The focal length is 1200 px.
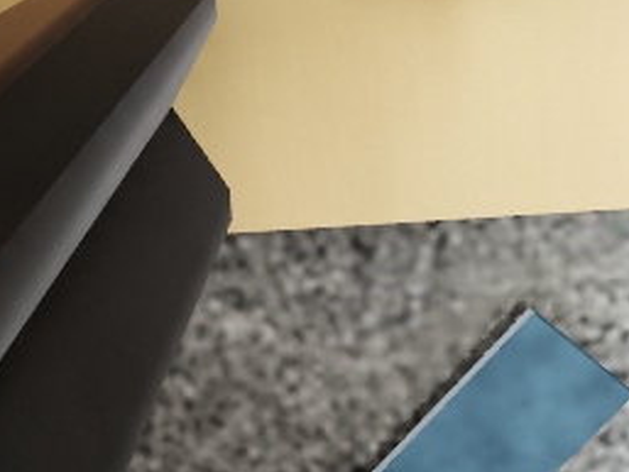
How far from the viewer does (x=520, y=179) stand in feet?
0.554

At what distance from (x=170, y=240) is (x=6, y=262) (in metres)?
0.037

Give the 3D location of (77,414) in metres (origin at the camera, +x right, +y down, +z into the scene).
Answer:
(-0.014, 0.010, 0.072)

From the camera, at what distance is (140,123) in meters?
0.079

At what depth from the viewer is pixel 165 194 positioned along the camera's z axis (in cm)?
9.7

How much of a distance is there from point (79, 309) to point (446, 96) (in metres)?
0.097

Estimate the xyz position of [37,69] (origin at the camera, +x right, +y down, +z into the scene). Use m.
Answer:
(-0.018, -0.011, 0.080)

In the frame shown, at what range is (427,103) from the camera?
0.167m

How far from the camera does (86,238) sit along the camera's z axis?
0.271ft

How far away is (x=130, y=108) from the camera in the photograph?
0.077 metres

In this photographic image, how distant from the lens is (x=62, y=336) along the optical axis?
7.5cm

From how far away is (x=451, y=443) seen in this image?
0.661 feet

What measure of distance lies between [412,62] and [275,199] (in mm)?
28

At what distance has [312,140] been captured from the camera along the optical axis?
17.1 centimetres

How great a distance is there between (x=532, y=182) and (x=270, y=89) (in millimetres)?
39

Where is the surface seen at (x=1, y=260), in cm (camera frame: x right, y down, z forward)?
(-1.4, 0.1, 5.6)
